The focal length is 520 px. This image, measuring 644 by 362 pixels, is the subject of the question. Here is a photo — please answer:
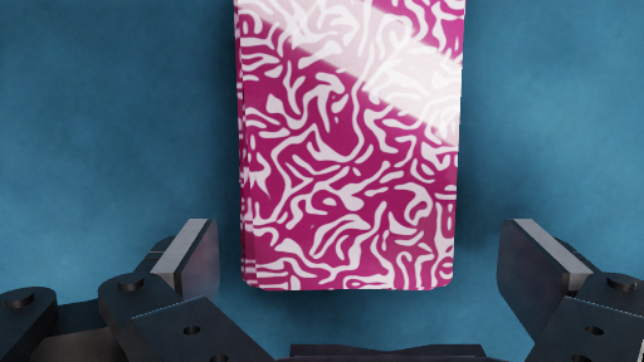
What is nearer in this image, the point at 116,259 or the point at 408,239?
the point at 408,239

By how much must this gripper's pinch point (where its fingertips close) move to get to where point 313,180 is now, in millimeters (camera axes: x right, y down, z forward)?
(-13, -19, -7)

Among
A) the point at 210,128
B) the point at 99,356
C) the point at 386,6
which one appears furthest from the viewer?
the point at 210,128

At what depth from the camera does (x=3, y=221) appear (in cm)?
16.4

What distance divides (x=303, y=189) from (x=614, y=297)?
0.257 feet

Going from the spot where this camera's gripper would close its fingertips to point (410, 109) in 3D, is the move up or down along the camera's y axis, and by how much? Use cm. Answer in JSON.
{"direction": "up", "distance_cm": 3.8}

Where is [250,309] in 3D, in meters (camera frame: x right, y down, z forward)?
(-0.024, 0.043, 0.173)

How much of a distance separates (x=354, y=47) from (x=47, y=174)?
0.102 meters

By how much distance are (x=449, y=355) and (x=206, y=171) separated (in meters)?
0.100

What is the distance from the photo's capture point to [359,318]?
0.173 m

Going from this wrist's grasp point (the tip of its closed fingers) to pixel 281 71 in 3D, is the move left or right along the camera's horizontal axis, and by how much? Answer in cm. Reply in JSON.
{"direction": "left", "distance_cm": 2.1}

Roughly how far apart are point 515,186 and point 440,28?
2.29 inches

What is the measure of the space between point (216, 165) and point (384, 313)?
0.241 feet

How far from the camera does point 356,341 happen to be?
17.6 centimetres

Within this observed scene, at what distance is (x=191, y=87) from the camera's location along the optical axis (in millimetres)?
152

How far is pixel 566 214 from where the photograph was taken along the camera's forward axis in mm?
163

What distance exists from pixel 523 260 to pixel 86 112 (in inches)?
5.10

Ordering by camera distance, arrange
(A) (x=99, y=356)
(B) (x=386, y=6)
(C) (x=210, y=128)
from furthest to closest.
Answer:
(C) (x=210, y=128), (B) (x=386, y=6), (A) (x=99, y=356)

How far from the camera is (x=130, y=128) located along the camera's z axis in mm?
156

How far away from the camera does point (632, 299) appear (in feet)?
0.311

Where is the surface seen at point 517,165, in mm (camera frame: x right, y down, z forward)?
(60, -5, 159)

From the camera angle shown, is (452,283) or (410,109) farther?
(452,283)

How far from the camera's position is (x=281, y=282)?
0.496 feet

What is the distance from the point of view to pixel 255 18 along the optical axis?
0.131 m

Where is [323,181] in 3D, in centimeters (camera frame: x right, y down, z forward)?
(0.1, 0.0, 14.3)

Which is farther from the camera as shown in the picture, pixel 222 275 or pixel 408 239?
pixel 222 275

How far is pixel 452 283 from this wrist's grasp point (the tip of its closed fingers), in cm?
4.1
